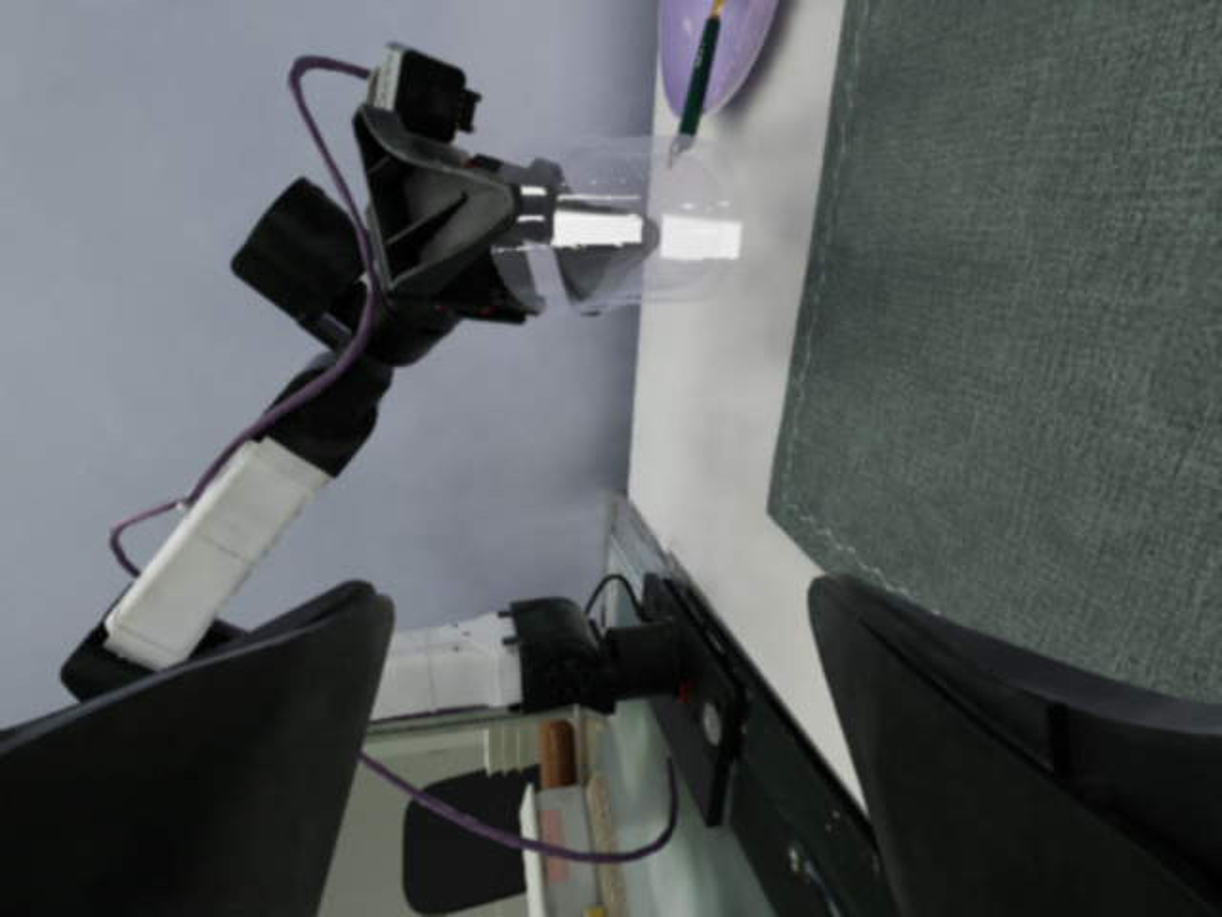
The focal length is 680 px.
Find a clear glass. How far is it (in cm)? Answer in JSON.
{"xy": [657, 216], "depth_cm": 25.7}
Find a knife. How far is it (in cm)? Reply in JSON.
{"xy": [711, 33], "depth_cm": 46.5}
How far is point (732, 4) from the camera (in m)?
0.490
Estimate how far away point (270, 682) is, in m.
0.097
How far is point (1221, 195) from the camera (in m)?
0.194
